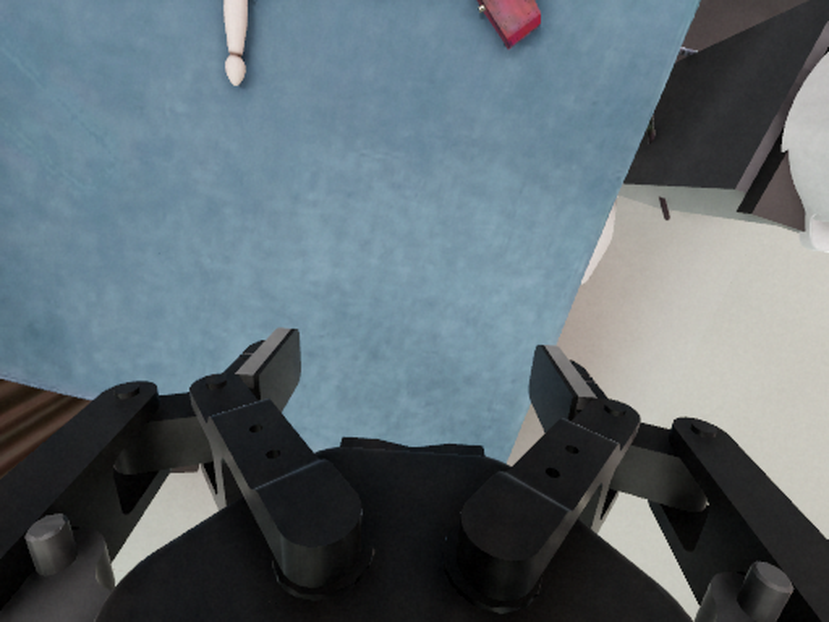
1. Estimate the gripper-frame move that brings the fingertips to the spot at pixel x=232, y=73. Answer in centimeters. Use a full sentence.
It's 13.7 centimeters to the left, 13.0 centimeters up and 18.8 centimeters forward in the gripper's frame.
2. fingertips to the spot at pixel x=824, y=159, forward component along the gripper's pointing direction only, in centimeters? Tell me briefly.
Roughly 15.8 centimeters ahead of the tips.
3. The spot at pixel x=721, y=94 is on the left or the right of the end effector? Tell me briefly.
Going by the photo, right.
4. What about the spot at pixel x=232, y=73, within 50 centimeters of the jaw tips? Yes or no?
Yes.
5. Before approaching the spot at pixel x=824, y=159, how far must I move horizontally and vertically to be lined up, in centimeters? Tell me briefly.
About 27.3 centimeters to the right and 7.2 centimeters up.
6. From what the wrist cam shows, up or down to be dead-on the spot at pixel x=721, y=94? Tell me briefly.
Go up to aim at the spot at pixel x=721, y=94.
